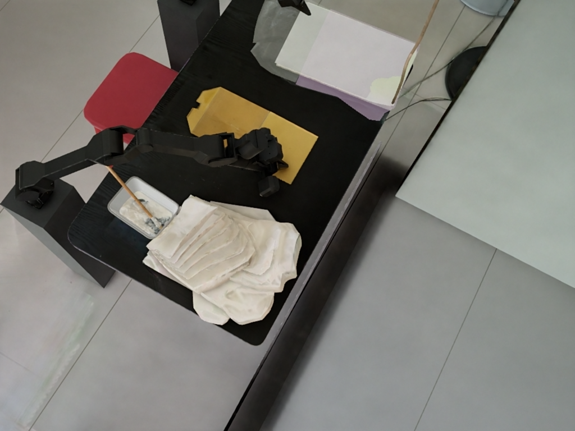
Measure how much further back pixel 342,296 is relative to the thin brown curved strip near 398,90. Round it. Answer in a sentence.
The gap is 2 feet.
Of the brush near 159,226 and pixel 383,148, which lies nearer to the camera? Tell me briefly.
Looks like the brush near 159,226.
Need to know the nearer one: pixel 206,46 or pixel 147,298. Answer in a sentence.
Pixel 206,46 is in front.
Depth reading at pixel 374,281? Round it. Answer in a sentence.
It's roughly 8 feet from the lens.
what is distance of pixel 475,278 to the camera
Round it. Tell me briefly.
Approximately 8 feet.
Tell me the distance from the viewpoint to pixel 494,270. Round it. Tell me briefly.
About 8 feet.
